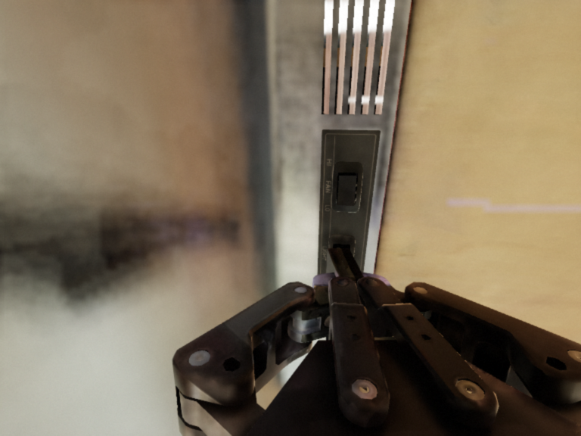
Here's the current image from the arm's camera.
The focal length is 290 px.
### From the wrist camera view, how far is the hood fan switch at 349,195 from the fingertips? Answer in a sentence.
Right now, the hood fan switch at 349,195 is 1.6 inches from the gripper tips.

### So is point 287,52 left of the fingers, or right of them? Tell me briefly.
Relative to my fingers, point 287,52 is on my left.

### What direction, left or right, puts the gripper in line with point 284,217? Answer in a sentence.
Compared with the jaws, point 284,217 is off to the left.

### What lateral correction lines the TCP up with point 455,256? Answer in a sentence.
The off-center distance of point 455,256 from the gripper centerline is 3.0 inches to the right.

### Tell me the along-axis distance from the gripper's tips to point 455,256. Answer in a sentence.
Looking down the gripper's axis, the fingertips are behind point 455,256 by 0.4 inches.

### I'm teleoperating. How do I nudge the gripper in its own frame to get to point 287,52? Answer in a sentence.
The gripper should go 1.1 inches to the left, 4.4 inches up and 0.2 inches forward.

